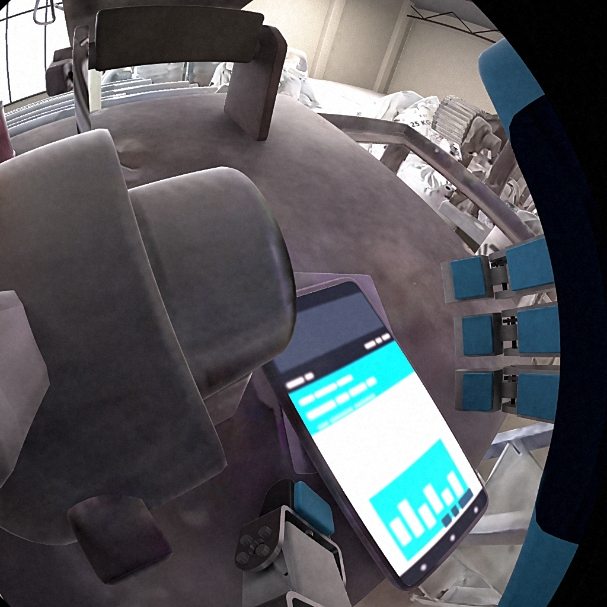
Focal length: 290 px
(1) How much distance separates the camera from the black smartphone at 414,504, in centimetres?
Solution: Maybe 10.6 cm.
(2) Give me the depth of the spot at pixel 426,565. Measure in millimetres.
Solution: Depth: 89 mm.
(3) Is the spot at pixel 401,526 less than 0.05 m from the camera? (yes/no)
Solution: No.
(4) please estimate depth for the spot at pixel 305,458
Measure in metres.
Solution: That's 0.117 m.
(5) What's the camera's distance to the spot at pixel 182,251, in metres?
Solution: Depth: 0.043 m.
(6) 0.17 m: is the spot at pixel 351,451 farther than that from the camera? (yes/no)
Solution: No.
